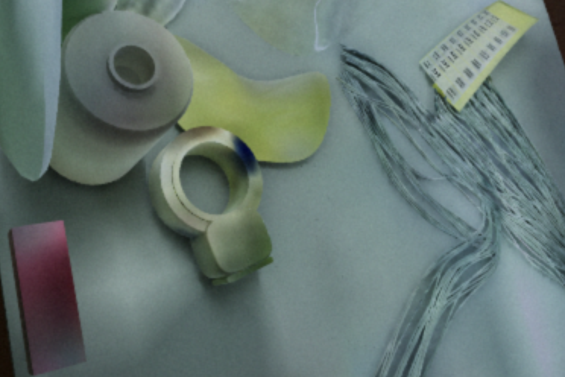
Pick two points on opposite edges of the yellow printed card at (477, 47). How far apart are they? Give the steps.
Physical size ~ 7.1 cm
Opposite edges: (457, 29), (496, 63)
Size in pixels = sqrt((496 - 457)**2 + (63 - 29)**2) = 52 px
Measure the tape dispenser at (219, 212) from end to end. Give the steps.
Physical size ~ 14.0 cm
Opposite edges: (180, 133), (250, 273)
Size in pixels = sqrt((250 - 180)**2 + (273 - 133)**2) = 157 px
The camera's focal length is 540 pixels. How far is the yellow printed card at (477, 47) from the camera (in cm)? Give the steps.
Depth = focal length * physical size / size in pixels = 540 * 7.1 / 52 = 73.7 cm
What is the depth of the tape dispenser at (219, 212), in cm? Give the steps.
Depth = focal length * physical size / size in pixels = 540 * 14.0 / 157 = 48.2 cm
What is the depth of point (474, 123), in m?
0.714
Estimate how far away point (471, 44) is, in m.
0.739
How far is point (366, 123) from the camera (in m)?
0.638
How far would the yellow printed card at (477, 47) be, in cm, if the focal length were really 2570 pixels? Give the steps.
Depth = focal length * physical size / size in pixels = 2570 * 7.1 / 52 = 350.9 cm
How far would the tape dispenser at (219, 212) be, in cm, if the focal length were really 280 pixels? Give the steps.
Depth = focal length * physical size / size in pixels = 280 * 14.0 / 157 = 25.0 cm
